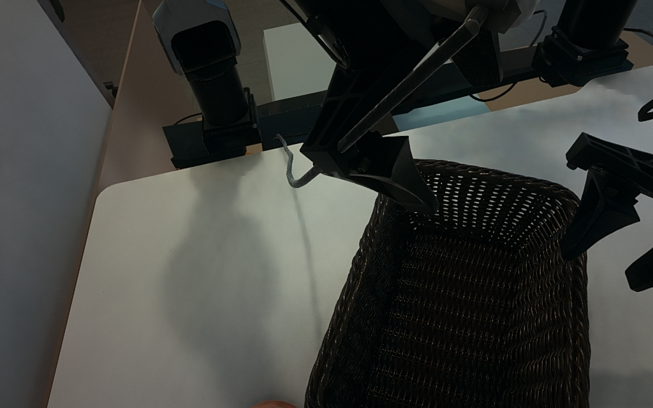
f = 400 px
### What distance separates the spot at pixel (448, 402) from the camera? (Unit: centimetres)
about 37.0 centimetres

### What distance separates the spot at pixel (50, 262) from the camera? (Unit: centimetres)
about 55.5 centimetres

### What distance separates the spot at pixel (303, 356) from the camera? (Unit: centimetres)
about 42.7 centimetres

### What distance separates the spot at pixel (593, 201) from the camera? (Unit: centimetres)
about 30.5 centimetres

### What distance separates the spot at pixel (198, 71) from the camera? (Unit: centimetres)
about 53.9 centimetres

